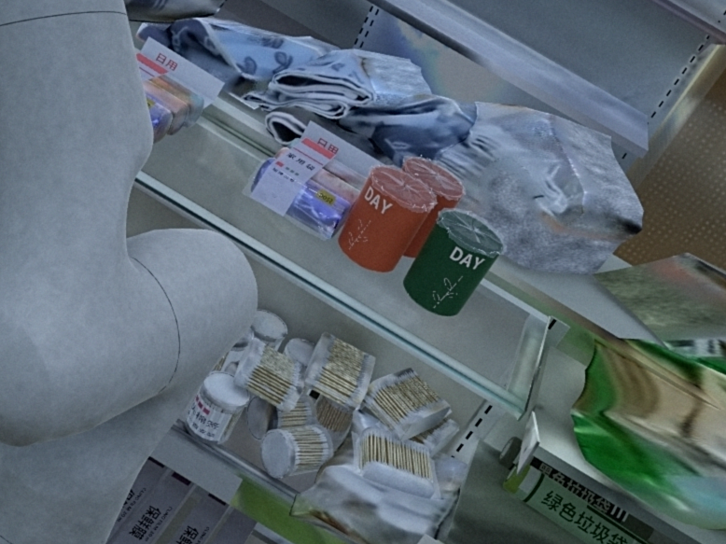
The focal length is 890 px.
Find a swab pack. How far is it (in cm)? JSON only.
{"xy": [374, 451], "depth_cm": 107.4}
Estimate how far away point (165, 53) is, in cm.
107.0
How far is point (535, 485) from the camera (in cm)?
112.0
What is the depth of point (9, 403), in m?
0.518
